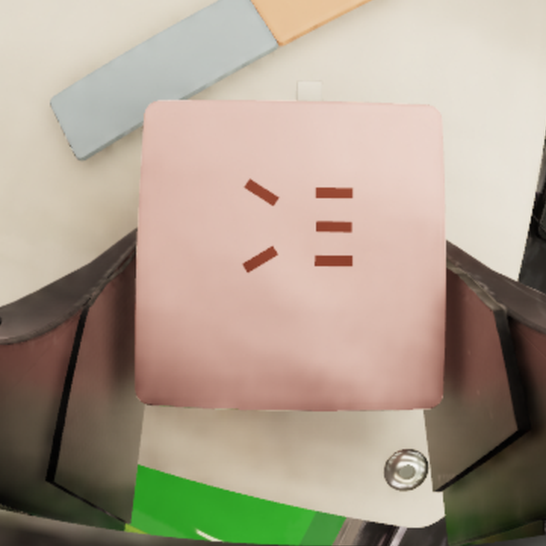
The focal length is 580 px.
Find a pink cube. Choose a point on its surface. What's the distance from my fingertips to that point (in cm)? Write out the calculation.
Where the fingertips would meet: pixel (291, 215), depth ≈ 14.2 cm
Pink cube: pixel (248, 307), depth ≈ 10.4 cm
Forward = object depth − fingertip depth = 10.4 − 14.2 = -3.8 cm
Right of the fingertips ≈ -0.8 cm
Down from the fingertips ≈ 1.6 cm
Distance = √(forward² + right² + down²) = √((-3.8)² + (-0.8)² + 1.6²) = 4.2 cm
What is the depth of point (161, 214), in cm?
10.6
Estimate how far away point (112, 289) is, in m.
0.101
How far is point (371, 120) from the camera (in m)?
0.108
